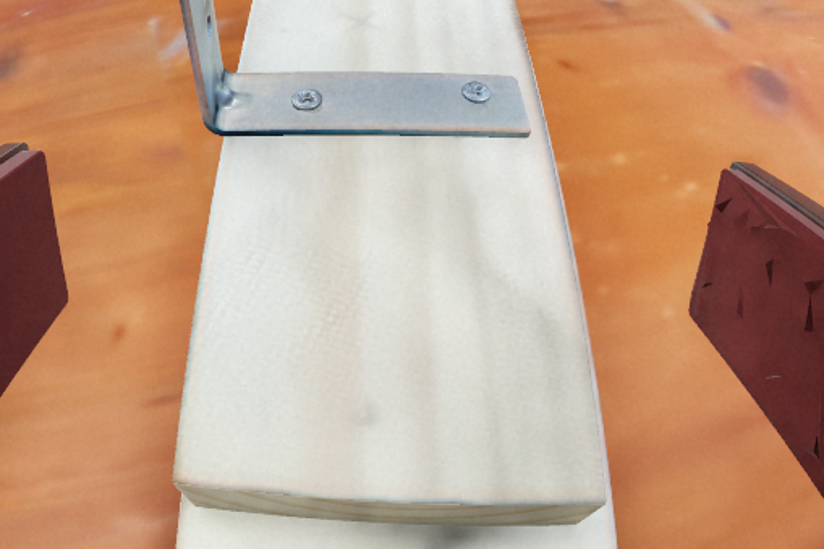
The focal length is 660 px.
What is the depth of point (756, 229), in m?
0.067
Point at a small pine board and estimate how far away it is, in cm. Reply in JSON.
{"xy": [365, 392], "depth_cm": 9.5}
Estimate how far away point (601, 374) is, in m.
0.132
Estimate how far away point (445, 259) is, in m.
0.109
